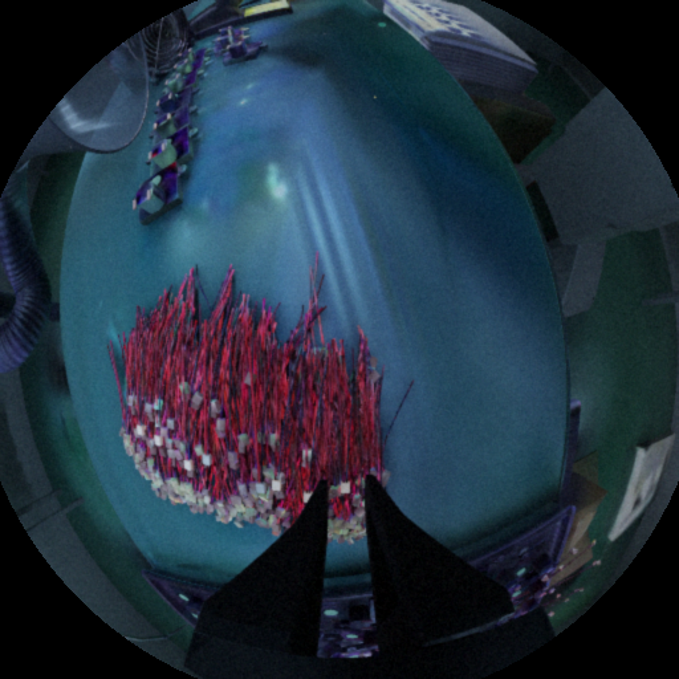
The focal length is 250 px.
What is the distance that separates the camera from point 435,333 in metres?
0.125

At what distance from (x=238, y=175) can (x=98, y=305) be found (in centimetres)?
13.9

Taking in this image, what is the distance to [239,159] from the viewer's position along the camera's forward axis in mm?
125

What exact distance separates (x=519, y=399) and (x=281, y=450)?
13.9 cm

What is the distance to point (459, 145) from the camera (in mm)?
124

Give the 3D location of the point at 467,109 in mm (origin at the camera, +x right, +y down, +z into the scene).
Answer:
(102, -183, 123)

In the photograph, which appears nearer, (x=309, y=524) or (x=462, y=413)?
(x=309, y=524)

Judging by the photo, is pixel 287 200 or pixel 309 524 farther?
pixel 287 200

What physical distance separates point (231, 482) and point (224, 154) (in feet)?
0.655

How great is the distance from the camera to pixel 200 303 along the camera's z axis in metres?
0.126

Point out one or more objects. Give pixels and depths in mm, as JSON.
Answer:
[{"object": "purple module", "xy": [161, 195], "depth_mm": 113}]

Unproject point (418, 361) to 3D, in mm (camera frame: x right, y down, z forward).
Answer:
(40, 11, 125)

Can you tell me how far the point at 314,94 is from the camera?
124 millimetres

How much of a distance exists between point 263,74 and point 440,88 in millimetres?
151

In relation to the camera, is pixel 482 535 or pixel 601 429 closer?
pixel 482 535

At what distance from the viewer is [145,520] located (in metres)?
0.128

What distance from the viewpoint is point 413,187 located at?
4.90 inches

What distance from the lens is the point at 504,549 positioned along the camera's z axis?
10.2 centimetres
